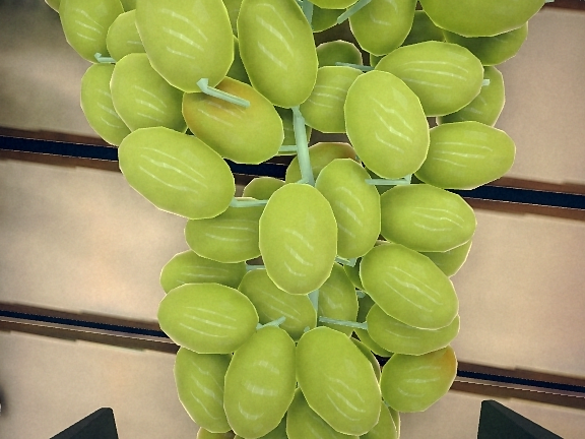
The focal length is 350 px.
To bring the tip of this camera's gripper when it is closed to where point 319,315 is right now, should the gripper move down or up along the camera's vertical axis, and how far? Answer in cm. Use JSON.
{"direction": "up", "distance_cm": 2.5}

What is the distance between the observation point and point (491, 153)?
0.090m

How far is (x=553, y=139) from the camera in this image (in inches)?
5.12

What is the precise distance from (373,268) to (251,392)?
4.3 cm

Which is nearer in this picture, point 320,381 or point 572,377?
point 320,381

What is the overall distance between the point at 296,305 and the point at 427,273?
0.037 metres

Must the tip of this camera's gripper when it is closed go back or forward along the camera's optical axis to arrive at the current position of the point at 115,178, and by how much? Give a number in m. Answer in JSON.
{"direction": "forward", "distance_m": 0.044}

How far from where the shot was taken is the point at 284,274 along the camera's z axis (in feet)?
0.247

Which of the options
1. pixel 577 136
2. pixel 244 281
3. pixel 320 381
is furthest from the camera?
pixel 577 136

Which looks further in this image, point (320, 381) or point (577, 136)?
point (577, 136)

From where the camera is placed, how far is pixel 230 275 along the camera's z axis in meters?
0.108

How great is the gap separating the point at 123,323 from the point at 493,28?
0.160 metres

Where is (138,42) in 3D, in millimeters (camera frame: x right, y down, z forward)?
(-42, -49, 96)

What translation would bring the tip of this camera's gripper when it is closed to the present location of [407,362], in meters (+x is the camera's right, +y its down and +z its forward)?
(0.036, -0.011, 0.015)

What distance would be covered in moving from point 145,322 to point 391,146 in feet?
0.396

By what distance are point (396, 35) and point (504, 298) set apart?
0.104 metres

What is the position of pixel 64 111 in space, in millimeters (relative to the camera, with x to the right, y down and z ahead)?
(-91, -43, 140)

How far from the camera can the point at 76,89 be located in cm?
13.9

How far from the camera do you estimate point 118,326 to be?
15.0 centimetres

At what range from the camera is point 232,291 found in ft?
0.320

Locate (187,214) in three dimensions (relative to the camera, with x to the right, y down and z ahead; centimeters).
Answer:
(-2.4, -0.1, 8.1)

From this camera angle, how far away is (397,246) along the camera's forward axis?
0.316 feet

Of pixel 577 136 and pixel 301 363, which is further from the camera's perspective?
pixel 577 136

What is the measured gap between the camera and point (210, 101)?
79 millimetres

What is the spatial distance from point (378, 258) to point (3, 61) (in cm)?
16.3

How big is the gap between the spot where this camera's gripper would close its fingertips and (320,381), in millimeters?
22

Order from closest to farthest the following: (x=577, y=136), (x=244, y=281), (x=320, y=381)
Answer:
(x=320, y=381) < (x=244, y=281) < (x=577, y=136)
